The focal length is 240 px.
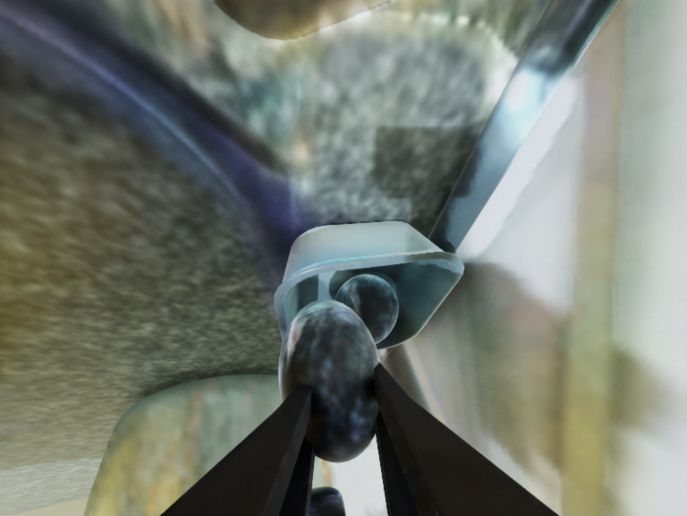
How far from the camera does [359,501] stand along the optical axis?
16.50 inches

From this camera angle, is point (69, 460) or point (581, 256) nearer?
point (581, 256)

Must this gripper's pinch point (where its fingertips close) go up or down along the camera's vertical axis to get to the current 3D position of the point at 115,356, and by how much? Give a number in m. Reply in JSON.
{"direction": "down", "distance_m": 0.027}

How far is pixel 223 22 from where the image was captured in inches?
2.96

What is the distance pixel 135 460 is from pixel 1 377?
116mm

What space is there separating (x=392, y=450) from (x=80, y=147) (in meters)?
0.156

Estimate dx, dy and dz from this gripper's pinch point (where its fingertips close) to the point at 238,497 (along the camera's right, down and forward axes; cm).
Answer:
(-1.9, -0.9, -6.3)

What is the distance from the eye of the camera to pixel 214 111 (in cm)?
9.1

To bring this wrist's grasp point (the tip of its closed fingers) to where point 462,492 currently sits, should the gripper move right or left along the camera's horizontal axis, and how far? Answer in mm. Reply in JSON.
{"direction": "right", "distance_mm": 19}

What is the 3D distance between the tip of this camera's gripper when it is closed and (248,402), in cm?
18.0

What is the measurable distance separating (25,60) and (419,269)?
0.183m

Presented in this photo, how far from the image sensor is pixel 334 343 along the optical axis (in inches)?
3.53

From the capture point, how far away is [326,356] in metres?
0.087

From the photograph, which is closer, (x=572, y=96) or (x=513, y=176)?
(x=572, y=96)

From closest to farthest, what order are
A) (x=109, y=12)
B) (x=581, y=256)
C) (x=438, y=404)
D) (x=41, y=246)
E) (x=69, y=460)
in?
(x=109, y=12) < (x=581, y=256) < (x=41, y=246) < (x=438, y=404) < (x=69, y=460)

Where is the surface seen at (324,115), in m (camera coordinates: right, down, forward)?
(-0.008, -0.059, 0.099)

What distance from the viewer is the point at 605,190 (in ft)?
0.281

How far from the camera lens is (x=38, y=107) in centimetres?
8.0

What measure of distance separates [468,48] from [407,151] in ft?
0.137

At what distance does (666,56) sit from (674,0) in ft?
0.048

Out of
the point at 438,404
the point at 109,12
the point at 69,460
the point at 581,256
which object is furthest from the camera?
the point at 69,460

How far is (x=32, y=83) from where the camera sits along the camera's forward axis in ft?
0.249

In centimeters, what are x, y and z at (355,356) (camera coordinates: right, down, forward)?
(0.4, 3.6, 8.9)

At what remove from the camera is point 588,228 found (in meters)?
0.091

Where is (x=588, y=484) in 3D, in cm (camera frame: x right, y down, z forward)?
(9.6, 8.8, 9.5)

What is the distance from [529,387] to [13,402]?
39.2 centimetres

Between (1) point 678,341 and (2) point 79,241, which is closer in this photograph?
(1) point 678,341
